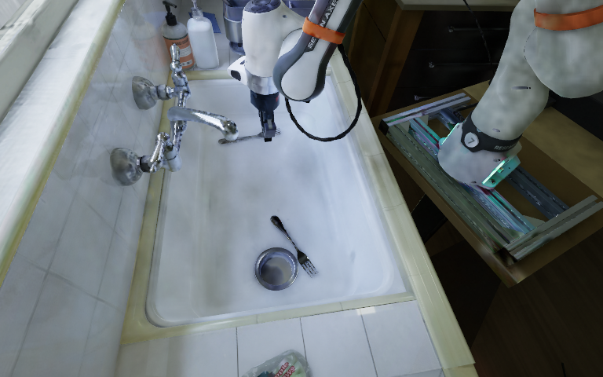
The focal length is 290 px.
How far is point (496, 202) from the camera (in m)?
0.72
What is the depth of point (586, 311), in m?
1.46
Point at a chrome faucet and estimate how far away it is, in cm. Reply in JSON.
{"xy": [210, 118], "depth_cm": 49.3}
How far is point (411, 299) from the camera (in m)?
0.53
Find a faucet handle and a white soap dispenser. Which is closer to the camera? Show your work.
Faucet handle: pixel (158, 148), depth: about 45.5 cm
White soap dispenser: pixel (206, 45), depth: about 84.4 cm
Comparison: 45.5 < 84.4
Closer to the camera: faucet handle
